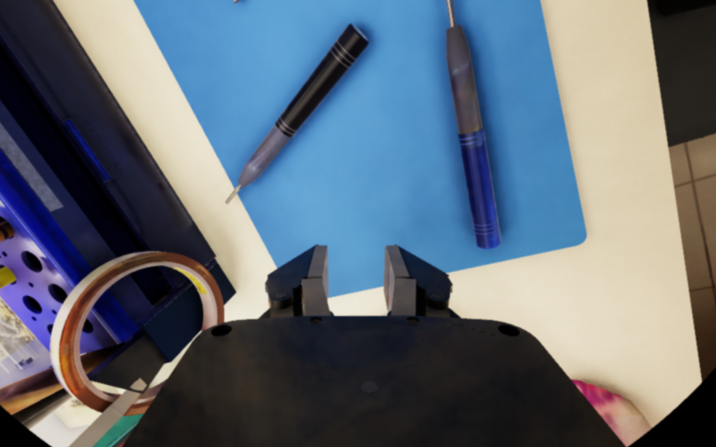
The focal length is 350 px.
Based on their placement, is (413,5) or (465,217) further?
(465,217)

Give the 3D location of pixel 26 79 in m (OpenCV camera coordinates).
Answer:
(-0.174, -0.076, 0.179)

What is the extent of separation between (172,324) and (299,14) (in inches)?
7.56

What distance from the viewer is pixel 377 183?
0.203 meters

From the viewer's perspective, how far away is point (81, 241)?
18.0 centimetres

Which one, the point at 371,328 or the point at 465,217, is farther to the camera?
the point at 465,217

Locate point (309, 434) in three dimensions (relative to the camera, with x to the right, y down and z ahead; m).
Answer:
(-0.008, 0.034, 0.054)

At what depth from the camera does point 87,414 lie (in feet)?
1.232

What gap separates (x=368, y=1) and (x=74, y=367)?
0.733 ft

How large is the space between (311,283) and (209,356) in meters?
0.063

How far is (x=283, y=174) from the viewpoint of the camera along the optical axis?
21.5 cm

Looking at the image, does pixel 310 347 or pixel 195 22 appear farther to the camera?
pixel 195 22

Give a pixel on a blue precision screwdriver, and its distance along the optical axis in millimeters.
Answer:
[484, 232], 187 millimeters

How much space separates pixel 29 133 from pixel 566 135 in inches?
10.84

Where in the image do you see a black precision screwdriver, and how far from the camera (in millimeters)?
[345, 52], 167 millimeters

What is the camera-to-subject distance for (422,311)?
0.140 metres

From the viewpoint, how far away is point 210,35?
19.1 cm

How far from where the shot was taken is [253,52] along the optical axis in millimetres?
189

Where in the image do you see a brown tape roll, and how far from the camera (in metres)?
(74, 303), 0.160 metres

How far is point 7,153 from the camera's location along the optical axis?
16.3cm
